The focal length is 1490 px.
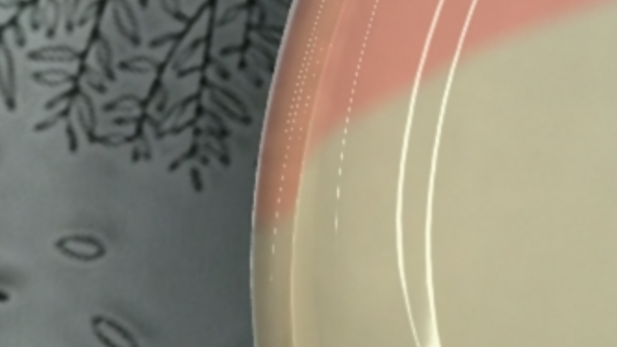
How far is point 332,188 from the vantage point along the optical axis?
0.530 feet

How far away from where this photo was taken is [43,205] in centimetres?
19.7

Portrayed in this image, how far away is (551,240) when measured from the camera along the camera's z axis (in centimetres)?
18.1

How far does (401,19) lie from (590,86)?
0.029 metres

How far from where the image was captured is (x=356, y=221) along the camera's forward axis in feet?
0.544

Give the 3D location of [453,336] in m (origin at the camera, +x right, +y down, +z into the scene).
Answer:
(0.018, 0.020, 0.183)

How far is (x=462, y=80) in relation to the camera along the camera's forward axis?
163mm

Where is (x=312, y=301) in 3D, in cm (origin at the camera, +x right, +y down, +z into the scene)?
(0.0, 1.4, 16.7)

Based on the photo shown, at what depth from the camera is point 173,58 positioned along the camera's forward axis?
0.194 meters

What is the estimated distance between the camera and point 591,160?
0.177 meters

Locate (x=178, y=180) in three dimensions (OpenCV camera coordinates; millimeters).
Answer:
(-17, 1, 202)

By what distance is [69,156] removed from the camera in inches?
7.69

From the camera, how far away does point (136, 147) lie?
198 millimetres

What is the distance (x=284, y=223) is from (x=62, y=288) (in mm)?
64

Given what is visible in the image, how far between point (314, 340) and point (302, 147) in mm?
33
